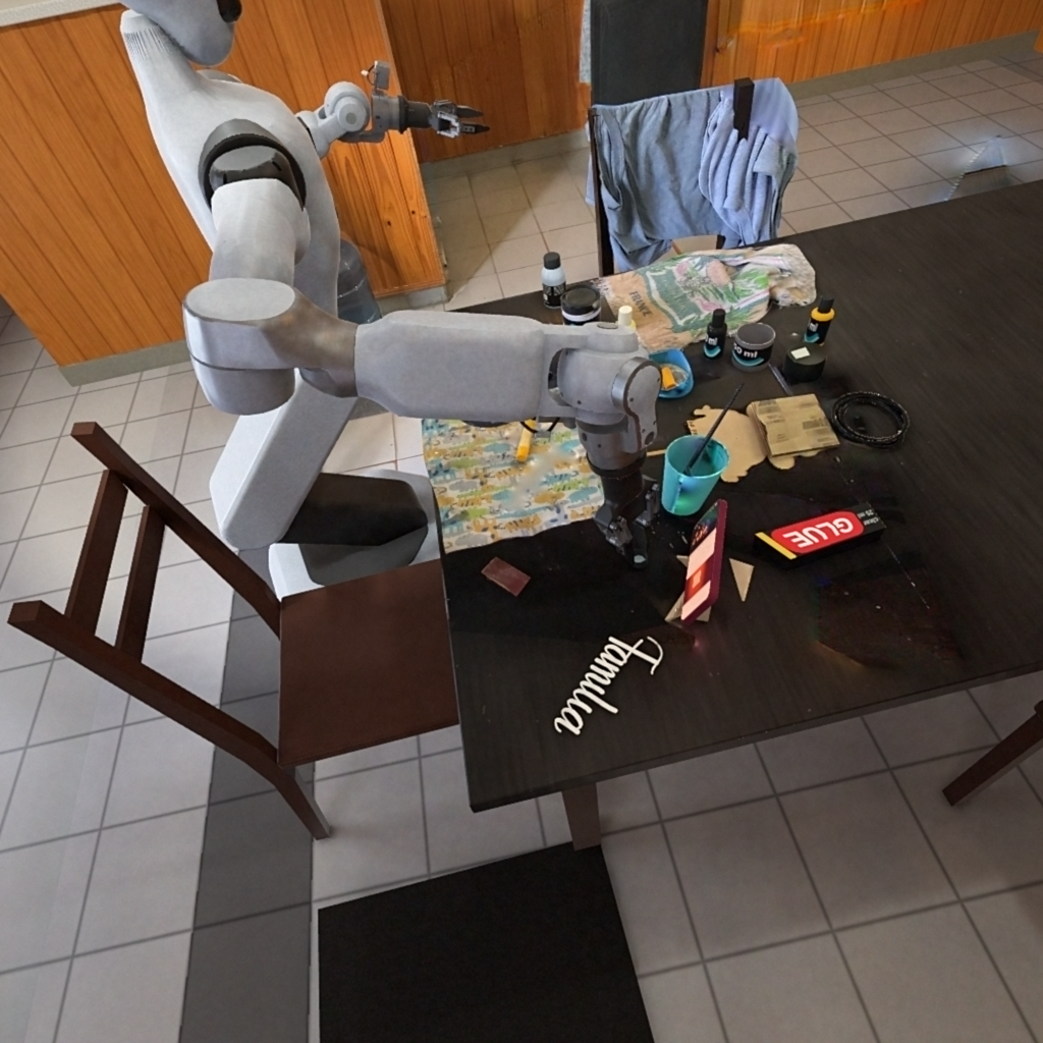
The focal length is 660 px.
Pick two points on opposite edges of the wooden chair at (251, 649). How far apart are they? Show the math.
Real size: about 62.1 cm
Edge pixels: (73, 578), (448, 727)
Apparent size = sqrt((448 - 73)^2 + (727 - 578)^2) = 404 px
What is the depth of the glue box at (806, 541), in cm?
84.4
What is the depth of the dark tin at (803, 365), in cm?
111.1
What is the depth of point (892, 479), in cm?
93.6
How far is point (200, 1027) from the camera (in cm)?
130.3
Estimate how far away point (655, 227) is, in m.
1.624
